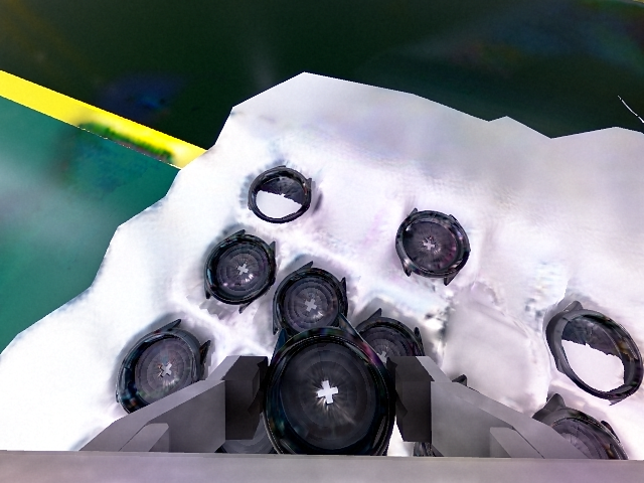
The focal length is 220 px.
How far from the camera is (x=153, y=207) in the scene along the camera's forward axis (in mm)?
152

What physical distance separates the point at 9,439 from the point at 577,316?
31.5 centimetres

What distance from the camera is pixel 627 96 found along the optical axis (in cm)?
20.4

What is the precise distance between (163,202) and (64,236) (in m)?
0.083

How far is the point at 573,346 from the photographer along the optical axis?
127 mm

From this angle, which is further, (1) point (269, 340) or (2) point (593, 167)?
(2) point (593, 167)

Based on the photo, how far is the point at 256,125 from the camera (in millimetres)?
174

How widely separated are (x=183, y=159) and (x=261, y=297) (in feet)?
0.448

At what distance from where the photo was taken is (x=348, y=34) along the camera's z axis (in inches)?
9.28

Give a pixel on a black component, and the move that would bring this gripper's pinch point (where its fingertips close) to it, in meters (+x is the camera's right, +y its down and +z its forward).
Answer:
(359,377), offset (0.012, 0.000, -0.004)

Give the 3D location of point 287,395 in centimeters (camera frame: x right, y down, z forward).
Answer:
(-1.3, 5.8, 8.1)

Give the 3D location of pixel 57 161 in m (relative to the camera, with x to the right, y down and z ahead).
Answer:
(-0.223, -0.067, 0.182)

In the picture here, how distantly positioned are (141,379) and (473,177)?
251 mm

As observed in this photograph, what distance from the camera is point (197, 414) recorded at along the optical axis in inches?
2.27

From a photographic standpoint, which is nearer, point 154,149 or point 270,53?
point 154,149

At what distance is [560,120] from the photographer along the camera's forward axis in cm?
19.6

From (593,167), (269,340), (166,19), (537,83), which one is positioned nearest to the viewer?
(269,340)

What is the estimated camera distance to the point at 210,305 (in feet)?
0.448
